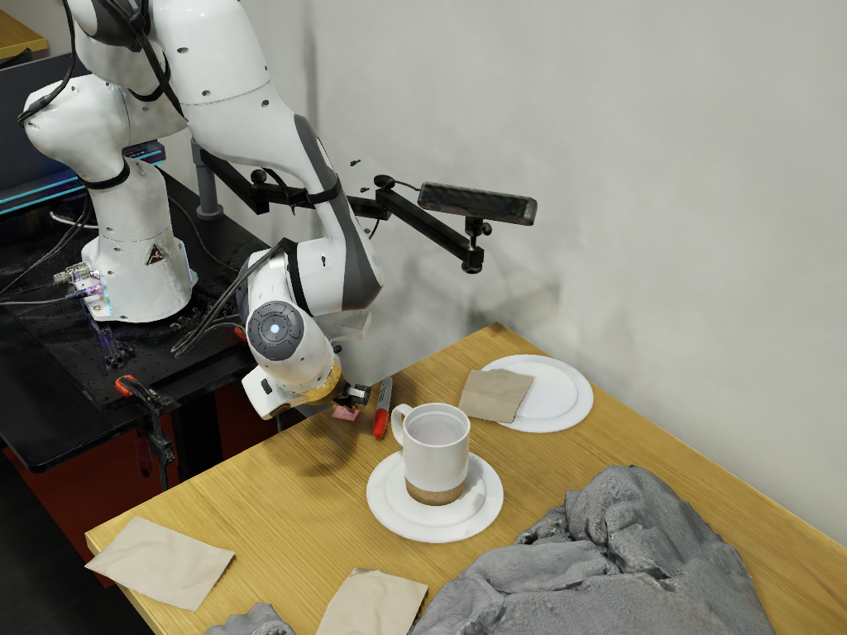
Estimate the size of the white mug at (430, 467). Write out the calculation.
Actual span ≈ 13.9 cm
Edge pixels: (430, 402), (430, 505)
Apparent span = 505 - 402 = 103 px
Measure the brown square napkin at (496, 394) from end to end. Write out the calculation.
Actual span ≈ 9.2 cm
Edge pixels: (464, 388), (522, 400)
Apparent span = √((522 - 464)² + (400 - 388)²) = 59 px
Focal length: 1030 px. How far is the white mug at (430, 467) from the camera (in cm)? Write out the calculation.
Distance from the camera = focal length × actual span / apparent span = 1030 × 13.9 / 103 = 139.0 cm
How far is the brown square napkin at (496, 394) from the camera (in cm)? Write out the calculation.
Distance from the camera = focal length × actual span / apparent span = 1030 × 9.2 / 59 = 160.6 cm
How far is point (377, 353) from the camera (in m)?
2.181
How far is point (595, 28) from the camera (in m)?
1.412
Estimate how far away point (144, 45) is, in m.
1.146
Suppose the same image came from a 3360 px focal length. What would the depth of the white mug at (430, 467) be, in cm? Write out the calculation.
Distance from the camera = focal length × actual span / apparent span = 3360 × 13.9 / 103 = 453.4 cm
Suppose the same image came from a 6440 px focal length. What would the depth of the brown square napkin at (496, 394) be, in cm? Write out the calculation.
Distance from the camera = focal length × actual span / apparent span = 6440 × 9.2 / 59 = 1004.2 cm
